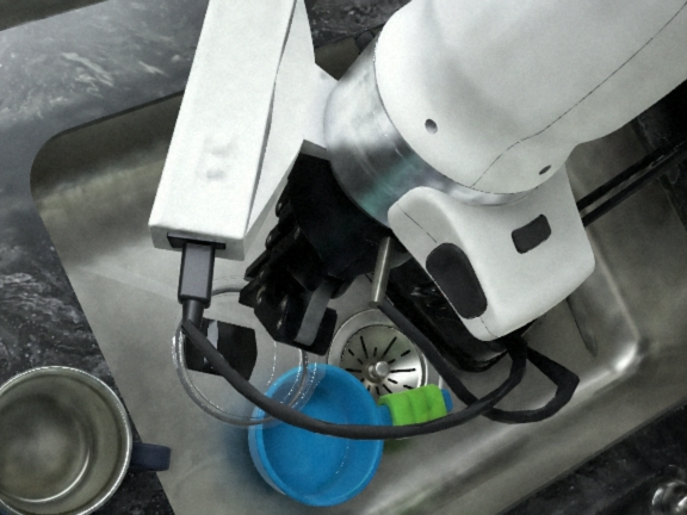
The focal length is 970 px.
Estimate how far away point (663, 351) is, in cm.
95.3
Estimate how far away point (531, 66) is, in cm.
30.3
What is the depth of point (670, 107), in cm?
89.6
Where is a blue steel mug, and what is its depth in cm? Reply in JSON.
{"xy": [53, 424], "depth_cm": 63.8}
